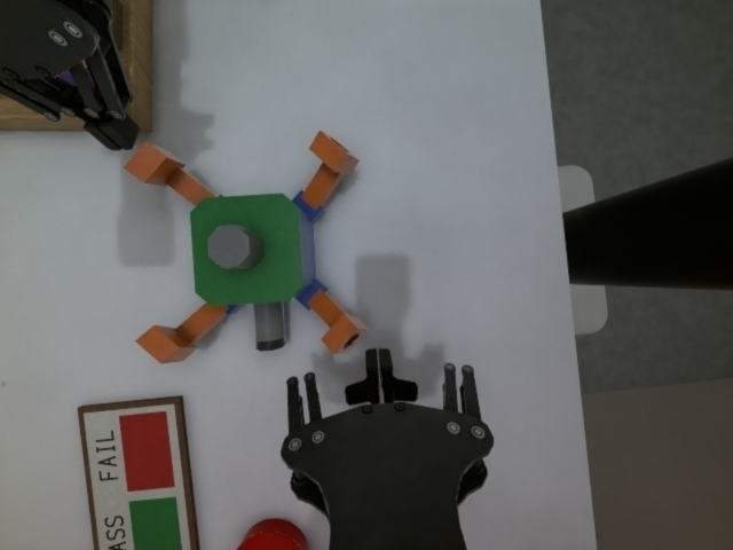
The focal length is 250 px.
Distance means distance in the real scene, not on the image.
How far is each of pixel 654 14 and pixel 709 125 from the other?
1.528 feet

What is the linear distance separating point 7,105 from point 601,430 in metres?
1.298

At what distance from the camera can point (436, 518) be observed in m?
0.081

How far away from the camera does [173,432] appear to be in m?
0.205

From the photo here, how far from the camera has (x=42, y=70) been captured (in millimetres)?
120

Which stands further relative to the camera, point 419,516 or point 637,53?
point 637,53

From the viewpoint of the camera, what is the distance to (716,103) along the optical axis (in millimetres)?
931

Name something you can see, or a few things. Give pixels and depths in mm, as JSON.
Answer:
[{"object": "housing", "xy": [332, 154], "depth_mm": 154}, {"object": "lid", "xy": [269, 264], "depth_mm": 159}, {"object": "card", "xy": [148, 484], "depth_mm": 205}]

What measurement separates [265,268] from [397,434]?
0.120 meters

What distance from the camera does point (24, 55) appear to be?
0.375 ft

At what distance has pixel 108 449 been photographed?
205mm

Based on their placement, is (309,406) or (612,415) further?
(612,415)

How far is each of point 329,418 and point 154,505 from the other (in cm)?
22.0

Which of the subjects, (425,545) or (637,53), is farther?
(637,53)

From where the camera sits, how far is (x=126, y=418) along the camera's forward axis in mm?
205

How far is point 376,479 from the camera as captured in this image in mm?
92

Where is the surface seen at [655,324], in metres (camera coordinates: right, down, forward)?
(1.101, 0.190, 0.941)

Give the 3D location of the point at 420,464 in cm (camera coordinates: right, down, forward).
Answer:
(2.1, 7.4, 9.6)
